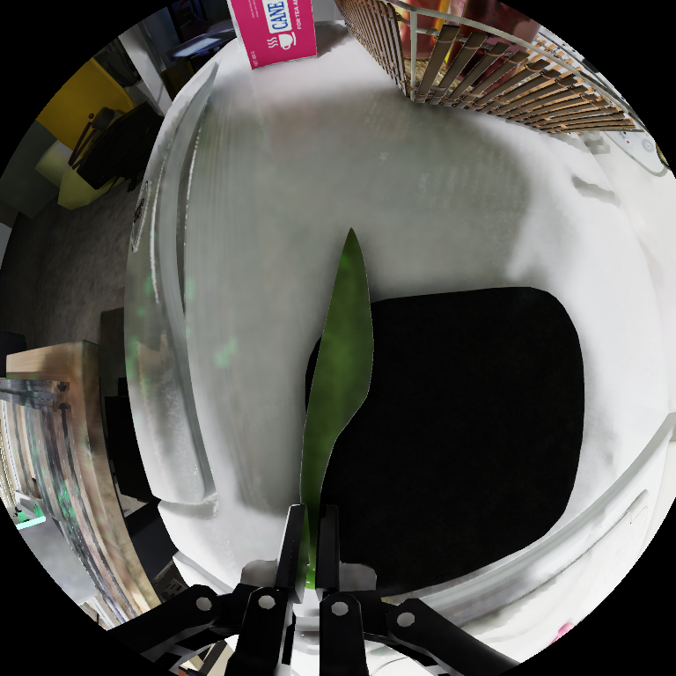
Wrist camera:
Judging from the image, how far is the green utensil at (349, 317) from the slatted basket at (419, 76)? Tell me briefly. Estimated: 0.250 m.
Judging from the image, how far is the spot at (143, 478) from the spot at (347, 356)? Tell me briefly. Estimated: 1.073 m.
Judging from the image, how far is the spot at (445, 444) from the spot at (570, 334)? Tell me briefly. Estimated: 0.079 m.
Judging from the image, how far is the spot at (504, 342) from the spot at (589, 198)? Tell me briefly. Estimated: 0.211 m.
Which is nearer in depth, the green utensil at (349, 317) or the slatted basket at (419, 76)? Tell me briefly. the green utensil
